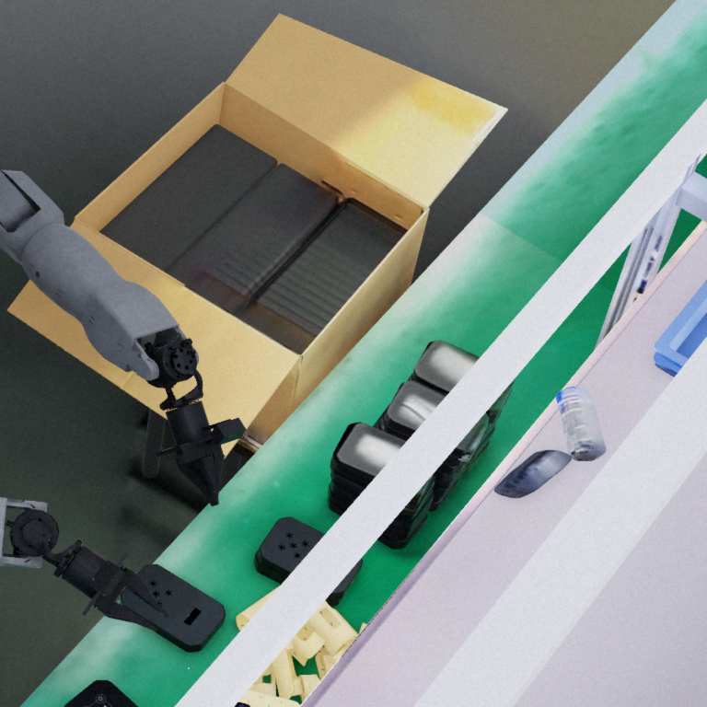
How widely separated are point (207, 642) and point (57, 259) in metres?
0.63

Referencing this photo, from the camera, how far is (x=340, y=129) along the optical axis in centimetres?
417.4

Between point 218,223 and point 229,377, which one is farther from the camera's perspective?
point 218,223

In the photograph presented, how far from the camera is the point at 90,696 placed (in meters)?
3.54

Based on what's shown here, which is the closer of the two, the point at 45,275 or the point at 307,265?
the point at 45,275

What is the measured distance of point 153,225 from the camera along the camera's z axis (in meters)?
4.10

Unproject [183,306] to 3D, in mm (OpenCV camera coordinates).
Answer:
(-268, -75, 3913)

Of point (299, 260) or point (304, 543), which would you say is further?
point (299, 260)

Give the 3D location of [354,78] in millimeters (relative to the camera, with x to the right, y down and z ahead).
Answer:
(2, -467, 4210)

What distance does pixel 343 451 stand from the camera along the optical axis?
12.223 ft

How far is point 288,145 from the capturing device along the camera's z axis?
422.6cm

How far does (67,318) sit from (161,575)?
18.35 inches

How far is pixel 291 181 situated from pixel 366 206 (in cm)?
13.5

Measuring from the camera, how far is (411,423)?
12.345ft

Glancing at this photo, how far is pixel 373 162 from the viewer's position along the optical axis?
4.15 meters

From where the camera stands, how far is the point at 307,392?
401.3 cm

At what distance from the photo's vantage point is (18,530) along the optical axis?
347.9 centimetres

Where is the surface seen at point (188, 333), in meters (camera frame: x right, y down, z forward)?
(-0.259, -0.031, 3.892)

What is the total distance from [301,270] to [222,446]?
16.14 inches

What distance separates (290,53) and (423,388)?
0.74 metres

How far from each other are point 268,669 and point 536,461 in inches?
24.36
